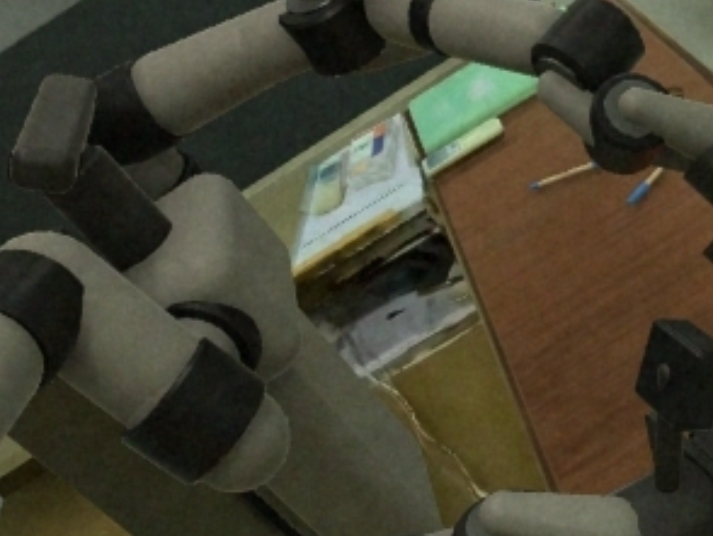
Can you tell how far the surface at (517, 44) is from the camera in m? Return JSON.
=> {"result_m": 0.709}
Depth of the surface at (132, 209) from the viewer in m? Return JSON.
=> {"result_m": 0.856}
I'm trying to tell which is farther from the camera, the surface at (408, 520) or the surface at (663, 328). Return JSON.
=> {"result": "surface at (408, 520)"}
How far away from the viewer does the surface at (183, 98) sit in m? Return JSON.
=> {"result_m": 0.925}
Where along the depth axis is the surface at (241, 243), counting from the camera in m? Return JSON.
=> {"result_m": 0.867}
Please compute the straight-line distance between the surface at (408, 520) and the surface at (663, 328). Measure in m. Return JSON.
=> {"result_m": 0.568}
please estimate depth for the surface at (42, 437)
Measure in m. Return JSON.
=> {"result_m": 0.918}
